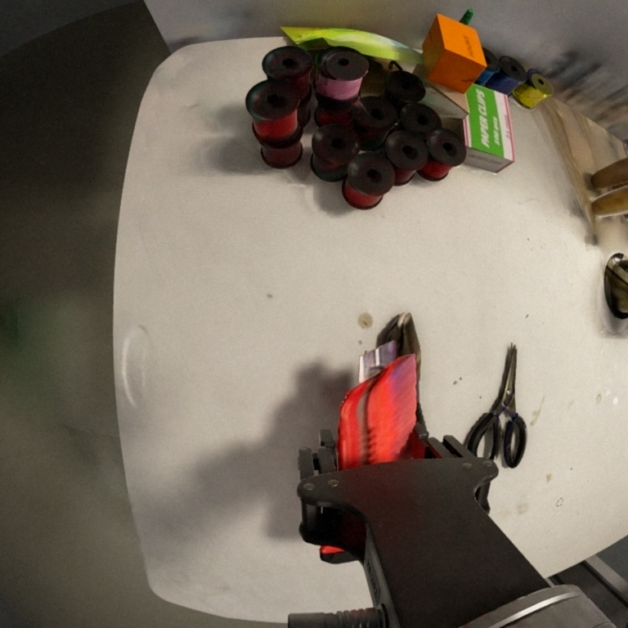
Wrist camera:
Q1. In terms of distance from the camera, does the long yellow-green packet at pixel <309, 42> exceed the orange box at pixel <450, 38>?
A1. Yes

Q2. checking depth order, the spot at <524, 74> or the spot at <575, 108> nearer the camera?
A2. The spot at <524, 74>

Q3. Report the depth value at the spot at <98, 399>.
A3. About 95.2 cm

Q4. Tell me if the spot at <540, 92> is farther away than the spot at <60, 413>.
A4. No

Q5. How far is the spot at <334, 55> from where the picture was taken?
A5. About 15.8 cm

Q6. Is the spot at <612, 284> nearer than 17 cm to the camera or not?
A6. No

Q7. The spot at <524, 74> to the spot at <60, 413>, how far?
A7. About 152.9 cm

